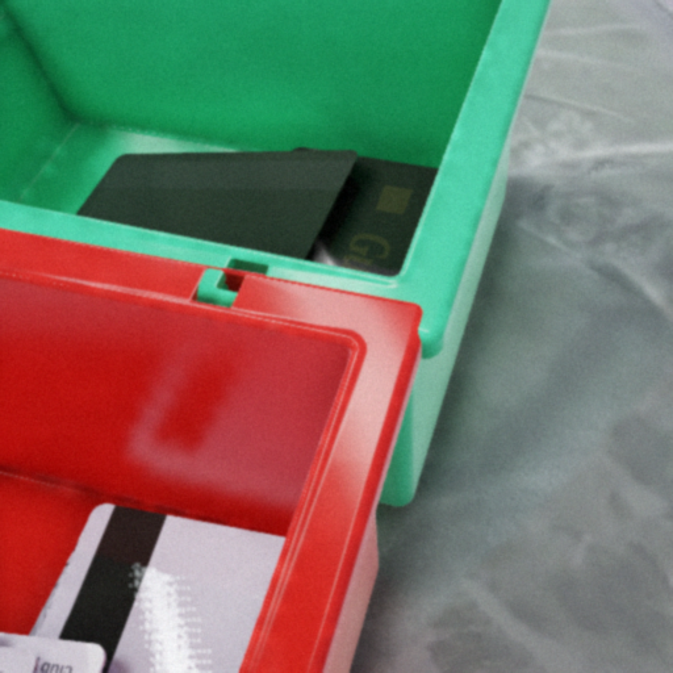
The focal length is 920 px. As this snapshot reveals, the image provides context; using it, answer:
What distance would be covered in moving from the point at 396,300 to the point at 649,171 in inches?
6.43

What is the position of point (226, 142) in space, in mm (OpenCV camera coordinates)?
(-35, -62, 293)

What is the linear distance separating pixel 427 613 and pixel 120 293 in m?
0.10

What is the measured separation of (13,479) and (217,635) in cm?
7.4

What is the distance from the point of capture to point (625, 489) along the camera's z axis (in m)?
0.21

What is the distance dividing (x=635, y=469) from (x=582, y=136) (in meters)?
0.12

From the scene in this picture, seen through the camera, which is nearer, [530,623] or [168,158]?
[530,623]

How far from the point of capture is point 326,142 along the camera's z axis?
0.916ft

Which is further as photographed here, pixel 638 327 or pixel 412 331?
pixel 638 327

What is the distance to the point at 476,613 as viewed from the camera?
0.651ft

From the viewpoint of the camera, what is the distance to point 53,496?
0.22 metres

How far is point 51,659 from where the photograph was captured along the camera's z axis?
17.5 centimetres

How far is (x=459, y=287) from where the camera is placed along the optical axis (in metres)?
0.15

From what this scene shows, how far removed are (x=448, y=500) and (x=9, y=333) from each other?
106mm

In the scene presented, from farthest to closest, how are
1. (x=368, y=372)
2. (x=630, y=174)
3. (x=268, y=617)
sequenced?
1. (x=630, y=174)
2. (x=368, y=372)
3. (x=268, y=617)

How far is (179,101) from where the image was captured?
286 mm

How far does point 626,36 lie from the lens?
0.32 metres

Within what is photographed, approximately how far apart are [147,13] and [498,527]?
0.566 ft

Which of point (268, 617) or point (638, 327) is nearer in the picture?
point (268, 617)

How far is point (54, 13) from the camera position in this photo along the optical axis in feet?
0.90

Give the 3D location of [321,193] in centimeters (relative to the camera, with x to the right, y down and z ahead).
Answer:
(-0.4, -3.8, 24.6)

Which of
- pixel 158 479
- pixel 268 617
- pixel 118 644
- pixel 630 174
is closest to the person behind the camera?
pixel 268 617

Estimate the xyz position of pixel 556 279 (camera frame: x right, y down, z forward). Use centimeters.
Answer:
(6.1, -1.6, 25.5)
